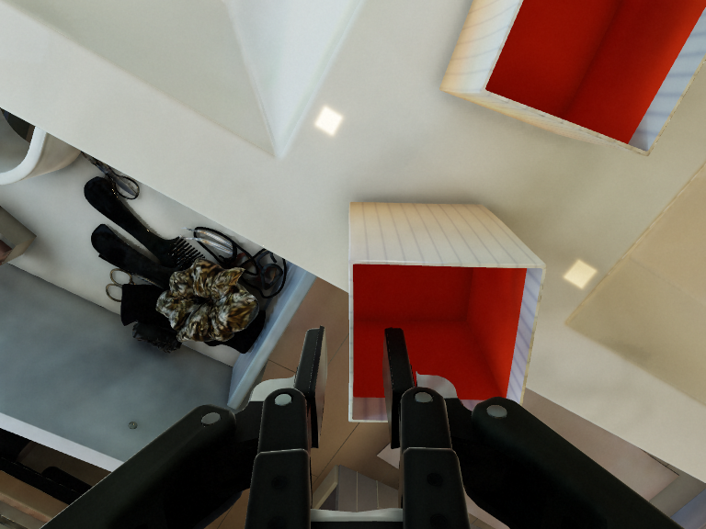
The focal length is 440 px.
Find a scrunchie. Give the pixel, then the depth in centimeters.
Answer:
[215, 280], 49.3 centimeters

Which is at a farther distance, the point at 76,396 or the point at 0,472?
the point at 0,472

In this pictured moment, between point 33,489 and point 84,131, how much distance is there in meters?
0.56

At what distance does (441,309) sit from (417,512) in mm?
183

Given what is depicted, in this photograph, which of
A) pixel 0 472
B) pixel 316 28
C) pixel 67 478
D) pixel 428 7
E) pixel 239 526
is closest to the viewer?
pixel 428 7

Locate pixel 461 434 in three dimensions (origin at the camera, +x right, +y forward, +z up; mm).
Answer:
(28, 110, -43)

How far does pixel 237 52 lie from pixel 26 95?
0.12m

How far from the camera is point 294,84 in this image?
9.09 inches

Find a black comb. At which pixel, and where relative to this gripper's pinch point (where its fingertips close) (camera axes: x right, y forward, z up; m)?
(133, 261), offset (-0.266, 0.366, 0.036)

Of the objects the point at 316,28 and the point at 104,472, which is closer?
the point at 316,28

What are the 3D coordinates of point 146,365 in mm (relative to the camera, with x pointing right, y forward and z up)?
(-247, 522, -122)

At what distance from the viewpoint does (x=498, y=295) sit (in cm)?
20.4

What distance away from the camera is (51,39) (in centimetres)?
21.0

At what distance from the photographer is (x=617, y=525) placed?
81 mm

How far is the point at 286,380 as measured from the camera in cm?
13.1

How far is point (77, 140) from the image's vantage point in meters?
0.23

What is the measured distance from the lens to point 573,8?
0.20 metres

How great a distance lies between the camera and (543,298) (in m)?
0.26

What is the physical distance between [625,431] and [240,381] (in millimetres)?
396
